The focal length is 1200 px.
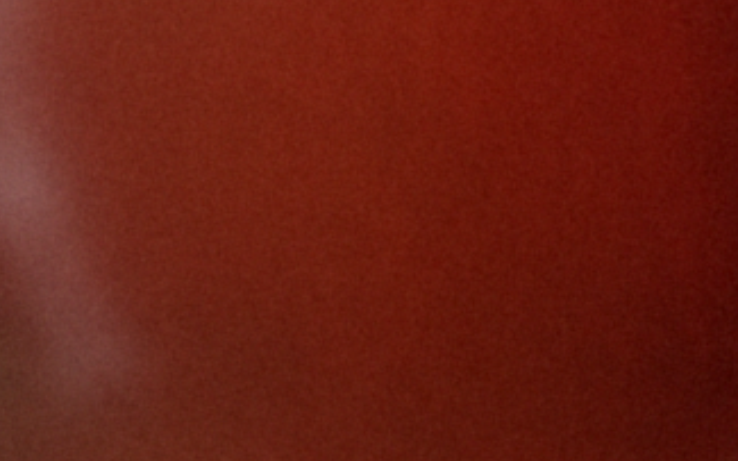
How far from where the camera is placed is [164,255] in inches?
1.89

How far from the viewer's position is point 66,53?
0.147 feet

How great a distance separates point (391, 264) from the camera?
1.88 inches

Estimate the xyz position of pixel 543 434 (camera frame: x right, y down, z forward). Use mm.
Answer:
(8, 9, 54)

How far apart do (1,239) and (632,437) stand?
0.030 m

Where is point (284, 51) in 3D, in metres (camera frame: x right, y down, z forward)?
(-0.003, -0.007, 0.044)

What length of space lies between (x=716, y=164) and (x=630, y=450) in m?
0.016

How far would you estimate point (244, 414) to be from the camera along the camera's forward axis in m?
0.052

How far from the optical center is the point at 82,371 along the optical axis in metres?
0.052

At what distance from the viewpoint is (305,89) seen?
4.4 cm

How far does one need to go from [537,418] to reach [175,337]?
0.65 inches

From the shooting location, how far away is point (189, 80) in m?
0.044

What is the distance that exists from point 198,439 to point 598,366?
0.018m

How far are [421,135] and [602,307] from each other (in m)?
0.012

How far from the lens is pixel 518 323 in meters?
0.050

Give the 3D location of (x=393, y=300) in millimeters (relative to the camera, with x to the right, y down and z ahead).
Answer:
(1, 3, 49)

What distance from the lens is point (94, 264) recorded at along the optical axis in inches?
1.92
